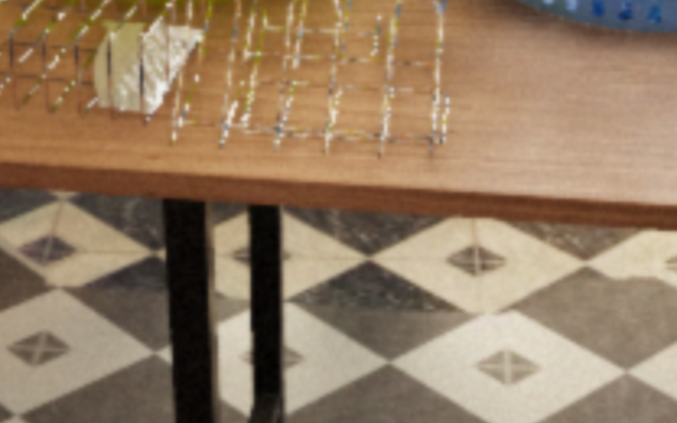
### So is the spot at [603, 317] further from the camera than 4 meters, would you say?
No.

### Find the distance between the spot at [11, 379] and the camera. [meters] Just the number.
1.9

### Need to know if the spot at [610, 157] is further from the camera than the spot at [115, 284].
No.

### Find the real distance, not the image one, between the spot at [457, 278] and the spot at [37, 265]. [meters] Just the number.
0.5

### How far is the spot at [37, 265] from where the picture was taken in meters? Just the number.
2.1

